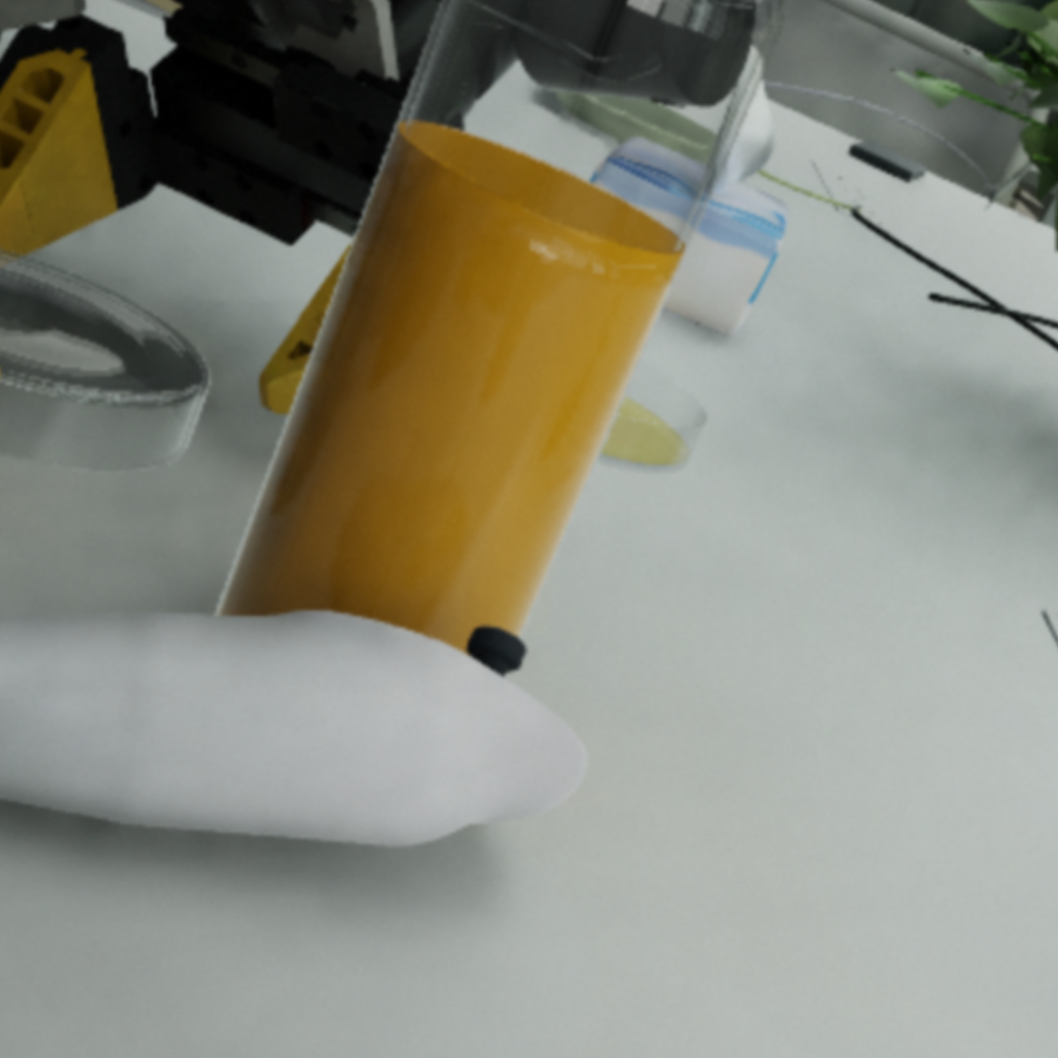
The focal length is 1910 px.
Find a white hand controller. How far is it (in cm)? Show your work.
Location: (460, 731)
Edge pixels: (211, 829), (228, 616)
Size in pixels = √((228 − 211)² + (829 − 616)²) = 214 px
Real size ≈ 3.8 cm
Depth = focal length × real size / size in pixels = 1910 × 3.8 / 214 = 33.9 cm
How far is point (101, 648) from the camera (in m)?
0.330
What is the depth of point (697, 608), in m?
0.587
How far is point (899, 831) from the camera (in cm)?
50.0
